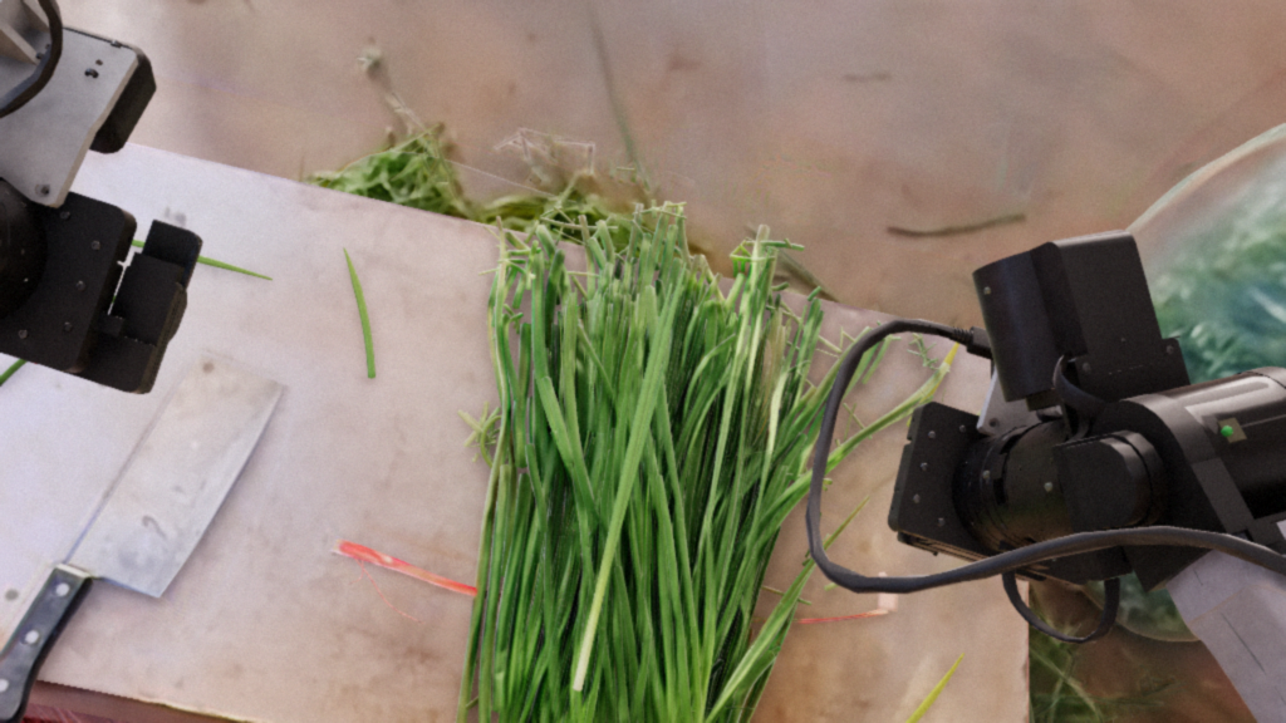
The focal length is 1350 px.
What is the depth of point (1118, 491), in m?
0.482
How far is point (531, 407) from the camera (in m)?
0.913
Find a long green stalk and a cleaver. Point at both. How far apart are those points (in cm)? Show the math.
Long green stalk: pixel (648, 396), depth ~ 90.3 cm
Cleaver: pixel (131, 557), depth ~ 83.7 cm
Gap across the image ~ 33.7 cm
Depth gap = 90.3 - 83.7 = 6.6 cm
Straight-line distance = sqrt(gap across the image**2 + depth gap**2) = sqrt(33.7**2 + 6.6**2) = 34.3 cm
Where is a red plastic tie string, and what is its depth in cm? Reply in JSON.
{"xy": [389, 561], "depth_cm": 87.0}
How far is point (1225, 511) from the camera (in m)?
0.456
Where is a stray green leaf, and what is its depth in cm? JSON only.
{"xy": [363, 308], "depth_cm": 96.3}
